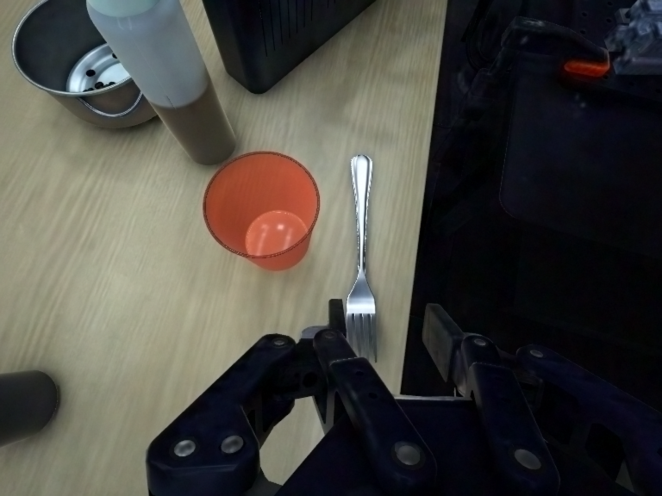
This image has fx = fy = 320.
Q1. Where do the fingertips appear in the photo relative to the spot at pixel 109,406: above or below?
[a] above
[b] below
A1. a

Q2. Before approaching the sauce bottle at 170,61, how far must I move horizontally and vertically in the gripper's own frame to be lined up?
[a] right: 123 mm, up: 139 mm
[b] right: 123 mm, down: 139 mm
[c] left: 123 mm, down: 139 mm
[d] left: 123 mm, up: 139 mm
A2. d

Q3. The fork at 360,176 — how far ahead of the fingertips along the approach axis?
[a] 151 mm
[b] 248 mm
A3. a

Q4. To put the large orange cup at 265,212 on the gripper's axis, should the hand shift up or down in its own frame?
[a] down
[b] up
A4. b

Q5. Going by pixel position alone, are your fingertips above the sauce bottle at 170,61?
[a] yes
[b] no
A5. b

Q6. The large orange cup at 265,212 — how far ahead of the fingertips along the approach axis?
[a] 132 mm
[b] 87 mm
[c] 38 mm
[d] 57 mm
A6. a

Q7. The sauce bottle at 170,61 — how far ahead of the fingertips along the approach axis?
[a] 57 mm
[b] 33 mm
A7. a

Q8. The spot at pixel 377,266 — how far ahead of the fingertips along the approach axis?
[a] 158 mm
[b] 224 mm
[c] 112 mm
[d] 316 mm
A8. c

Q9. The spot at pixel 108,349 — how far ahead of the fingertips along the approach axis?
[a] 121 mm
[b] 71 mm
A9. b

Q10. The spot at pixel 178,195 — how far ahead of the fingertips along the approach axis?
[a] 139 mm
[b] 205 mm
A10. a

